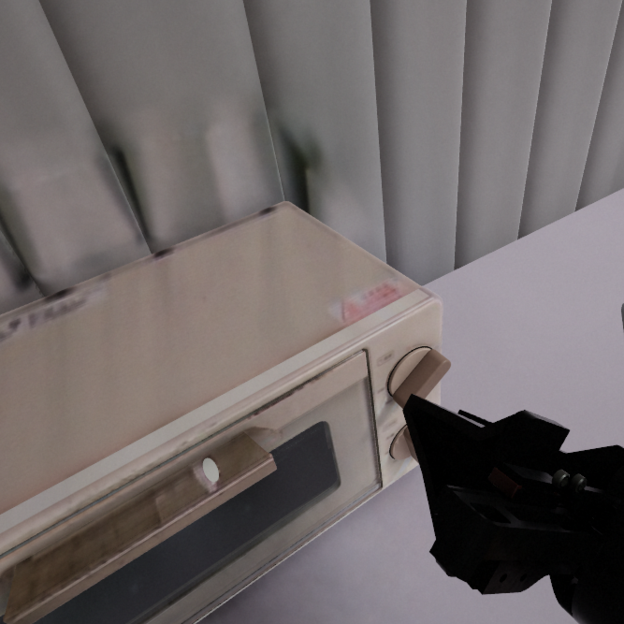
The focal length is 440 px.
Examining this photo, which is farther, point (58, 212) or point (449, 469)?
point (58, 212)

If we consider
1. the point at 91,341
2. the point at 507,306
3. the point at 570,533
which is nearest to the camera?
the point at 570,533

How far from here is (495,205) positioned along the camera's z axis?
0.618 metres

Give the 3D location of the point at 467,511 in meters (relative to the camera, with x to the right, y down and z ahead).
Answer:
(0.040, 0.052, 0.117)

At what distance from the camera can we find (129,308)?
1.079 feet

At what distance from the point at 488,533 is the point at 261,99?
1.303 feet

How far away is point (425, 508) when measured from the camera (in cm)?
38.8

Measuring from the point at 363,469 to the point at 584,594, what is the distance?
0.207m

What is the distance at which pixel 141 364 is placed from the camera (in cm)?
27.9

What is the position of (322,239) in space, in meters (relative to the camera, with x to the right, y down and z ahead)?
(0.009, -0.060, 0.362)

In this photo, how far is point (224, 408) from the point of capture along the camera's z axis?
24.0 cm

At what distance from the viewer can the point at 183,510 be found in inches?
8.64

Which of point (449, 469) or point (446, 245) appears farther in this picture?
point (446, 245)

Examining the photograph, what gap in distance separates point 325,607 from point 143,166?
0.385 metres

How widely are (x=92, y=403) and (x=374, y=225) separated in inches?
14.83

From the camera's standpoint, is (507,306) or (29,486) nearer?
(29,486)

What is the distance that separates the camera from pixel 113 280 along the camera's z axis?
36.4 centimetres

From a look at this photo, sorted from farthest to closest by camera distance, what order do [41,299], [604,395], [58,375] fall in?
[604,395]
[41,299]
[58,375]

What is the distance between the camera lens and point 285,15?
36.7cm

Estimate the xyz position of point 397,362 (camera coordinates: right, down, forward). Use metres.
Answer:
(0.057, 0.033, 0.295)

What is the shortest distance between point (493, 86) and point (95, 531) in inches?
22.37

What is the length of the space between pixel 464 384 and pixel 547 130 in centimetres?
37.9

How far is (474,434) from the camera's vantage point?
17.0cm
